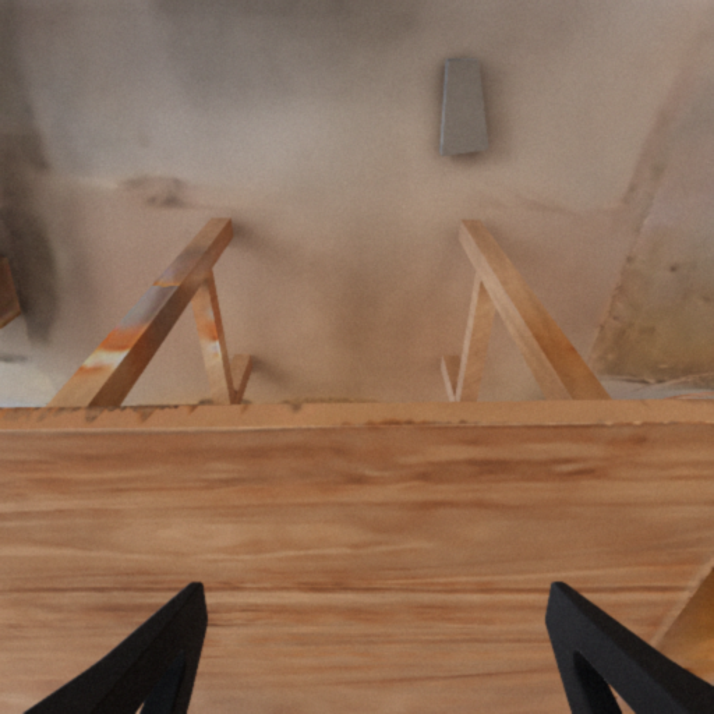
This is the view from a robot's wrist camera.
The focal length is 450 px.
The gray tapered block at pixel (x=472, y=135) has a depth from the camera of 33 inches.
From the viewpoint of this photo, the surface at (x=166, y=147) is 34 inches away.
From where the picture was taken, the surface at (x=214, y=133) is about 34 inches away.
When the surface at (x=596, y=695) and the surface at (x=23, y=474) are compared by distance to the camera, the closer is the surface at (x=596, y=695).
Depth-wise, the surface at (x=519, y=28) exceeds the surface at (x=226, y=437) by 23 inches.
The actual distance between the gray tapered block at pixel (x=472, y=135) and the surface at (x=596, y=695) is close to 35 inches.
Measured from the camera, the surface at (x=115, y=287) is 41 inches away.
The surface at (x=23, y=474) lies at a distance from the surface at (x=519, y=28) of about 37 inches.
